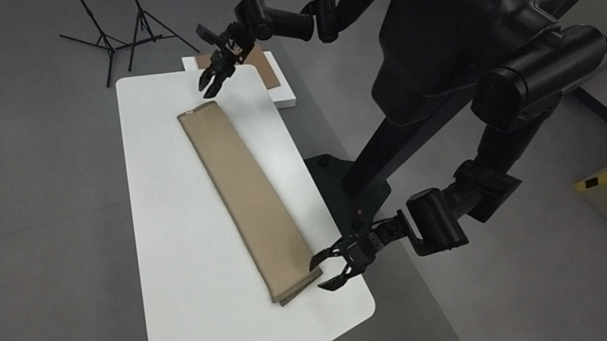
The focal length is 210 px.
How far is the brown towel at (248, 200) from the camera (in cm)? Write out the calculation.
Physical size ≈ 17.1 cm
Endpoints: (228, 212), (273, 188)
Size in the image = √((273 - 228)² + (212 - 188)²) = 51 px
Depth = focal length × physical size / size in the image = 210 × 17.1 / 51 = 70.4 cm
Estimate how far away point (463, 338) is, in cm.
135.5
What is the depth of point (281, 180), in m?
0.787
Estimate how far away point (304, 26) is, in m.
0.749
